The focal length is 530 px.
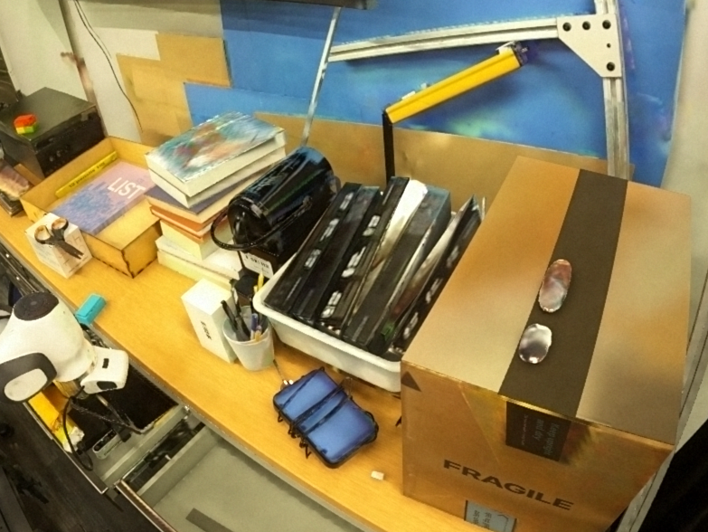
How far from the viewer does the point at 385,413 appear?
2.554 feet

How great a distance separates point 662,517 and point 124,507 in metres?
1.662

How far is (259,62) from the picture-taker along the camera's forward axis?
142.3 cm

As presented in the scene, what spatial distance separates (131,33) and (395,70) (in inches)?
46.44

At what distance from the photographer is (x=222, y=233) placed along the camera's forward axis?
3.293ft

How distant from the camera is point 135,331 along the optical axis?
93.9cm

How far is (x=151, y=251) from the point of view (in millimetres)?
1076

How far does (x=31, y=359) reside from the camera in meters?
0.646

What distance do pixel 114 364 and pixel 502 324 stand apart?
0.598 m

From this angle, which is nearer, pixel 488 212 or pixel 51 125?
pixel 488 212

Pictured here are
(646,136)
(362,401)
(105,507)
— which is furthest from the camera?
(105,507)

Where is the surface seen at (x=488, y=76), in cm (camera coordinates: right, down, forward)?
(26.5, -36.4, 95.4)

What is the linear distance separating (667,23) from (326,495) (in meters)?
0.955

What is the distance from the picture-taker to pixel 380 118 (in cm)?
129.6

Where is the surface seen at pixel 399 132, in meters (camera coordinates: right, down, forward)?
(0.110, -0.321, 1.241)

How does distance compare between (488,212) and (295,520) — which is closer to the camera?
(488,212)

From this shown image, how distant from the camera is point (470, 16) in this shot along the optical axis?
3.222 feet
